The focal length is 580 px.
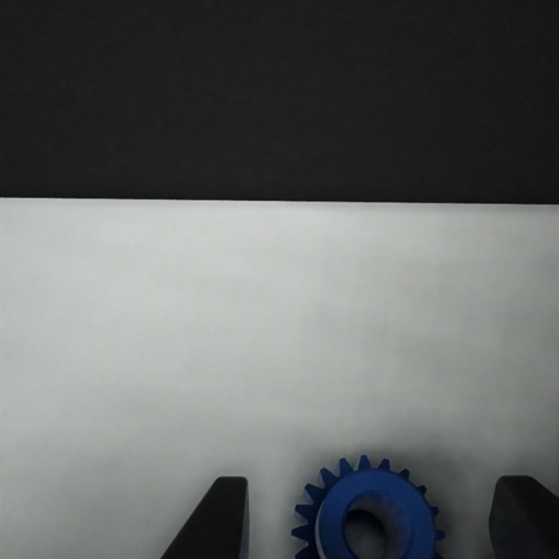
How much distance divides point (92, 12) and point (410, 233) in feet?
0.36

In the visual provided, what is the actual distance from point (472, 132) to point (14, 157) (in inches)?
4.36

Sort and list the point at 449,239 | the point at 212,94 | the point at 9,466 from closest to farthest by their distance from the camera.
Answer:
1. the point at 9,466
2. the point at 449,239
3. the point at 212,94

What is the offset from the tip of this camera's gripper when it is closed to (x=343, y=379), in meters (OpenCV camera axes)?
(-0.001, -0.013, 0.026)

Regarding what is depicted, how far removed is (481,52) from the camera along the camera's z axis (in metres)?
0.15

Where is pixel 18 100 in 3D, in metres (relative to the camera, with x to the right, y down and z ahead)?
(-0.066, -0.046, 0.146)

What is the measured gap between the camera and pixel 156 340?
0.360 feet

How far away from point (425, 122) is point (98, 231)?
3.24 inches

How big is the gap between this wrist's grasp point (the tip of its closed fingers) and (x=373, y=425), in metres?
0.02

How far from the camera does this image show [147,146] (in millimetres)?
139

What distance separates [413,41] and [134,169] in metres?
0.08

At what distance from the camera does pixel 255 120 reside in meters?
0.14

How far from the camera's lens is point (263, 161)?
13.7 cm

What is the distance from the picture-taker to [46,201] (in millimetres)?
124

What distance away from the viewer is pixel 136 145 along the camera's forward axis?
13.9cm

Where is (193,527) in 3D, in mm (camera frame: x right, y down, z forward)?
(-10, 28, 65)

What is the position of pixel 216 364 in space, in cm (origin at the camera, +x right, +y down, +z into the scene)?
(-1.2, 1.6, 10.7)

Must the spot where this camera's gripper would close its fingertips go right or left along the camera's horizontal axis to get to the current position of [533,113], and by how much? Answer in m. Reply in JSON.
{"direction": "right", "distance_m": 0.051}

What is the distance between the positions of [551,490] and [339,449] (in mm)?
36

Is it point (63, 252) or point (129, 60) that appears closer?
point (63, 252)

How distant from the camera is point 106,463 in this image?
0.10 m

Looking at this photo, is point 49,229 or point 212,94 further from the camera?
point 212,94

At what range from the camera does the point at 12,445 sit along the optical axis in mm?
101

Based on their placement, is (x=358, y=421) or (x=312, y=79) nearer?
(x=358, y=421)

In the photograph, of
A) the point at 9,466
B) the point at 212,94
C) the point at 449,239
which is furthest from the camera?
the point at 212,94

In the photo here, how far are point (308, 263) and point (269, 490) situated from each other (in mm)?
44
